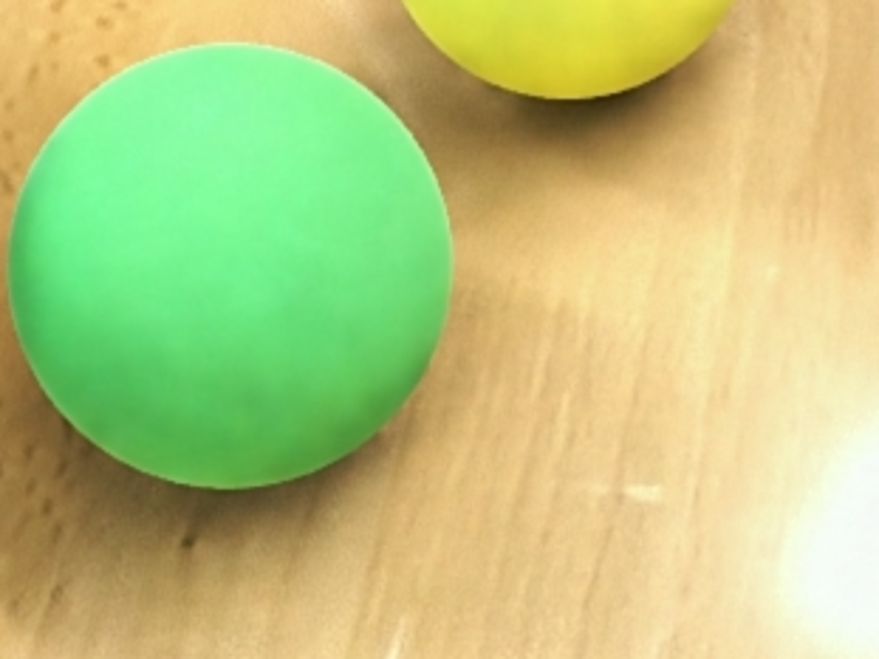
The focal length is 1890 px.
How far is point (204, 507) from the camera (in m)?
0.267
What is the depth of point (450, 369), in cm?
27.9
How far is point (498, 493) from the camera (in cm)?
26.4
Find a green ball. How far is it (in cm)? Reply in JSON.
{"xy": [182, 301], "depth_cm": 22.9}
